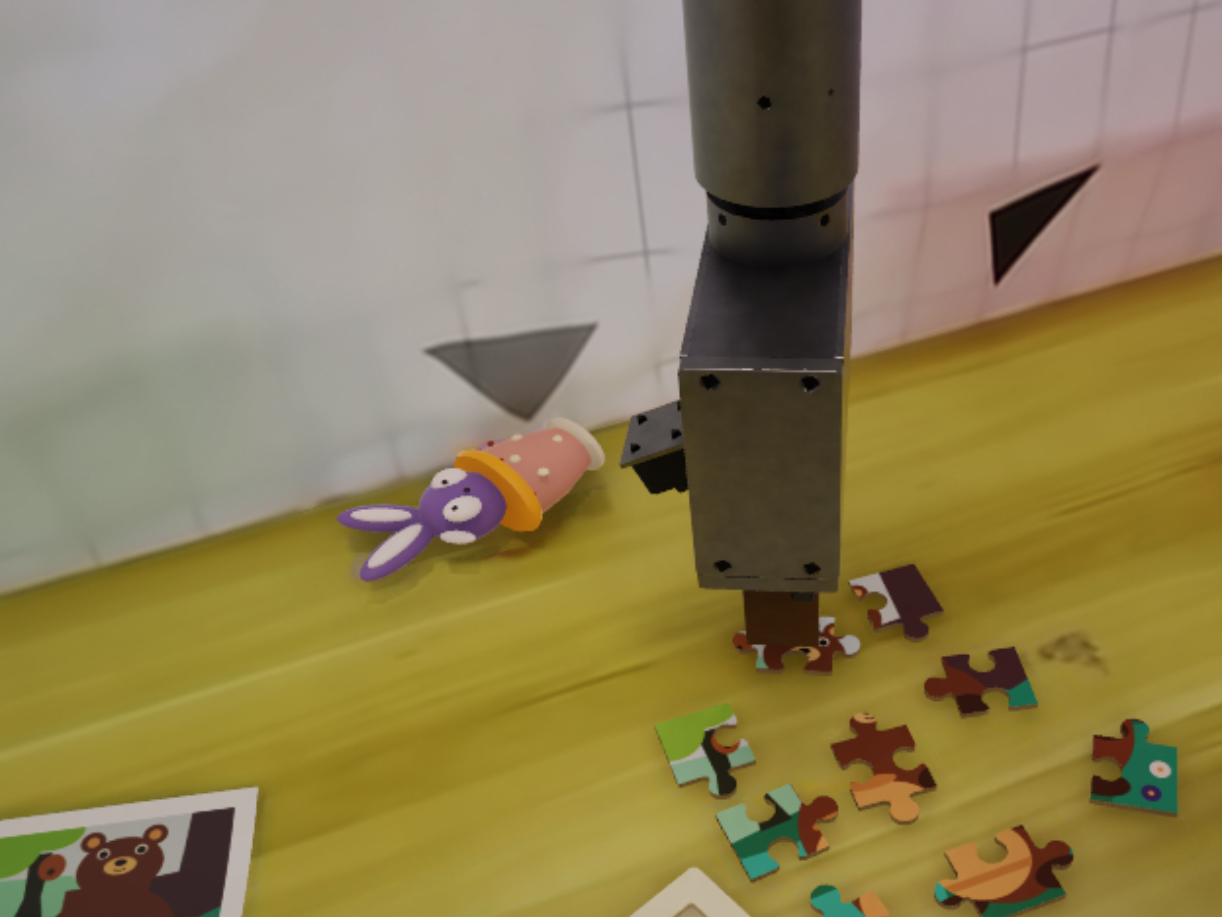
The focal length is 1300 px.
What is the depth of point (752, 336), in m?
0.35
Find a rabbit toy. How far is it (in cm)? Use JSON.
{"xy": [453, 512], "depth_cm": 53.1}
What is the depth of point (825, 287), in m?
0.37
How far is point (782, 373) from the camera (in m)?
0.34
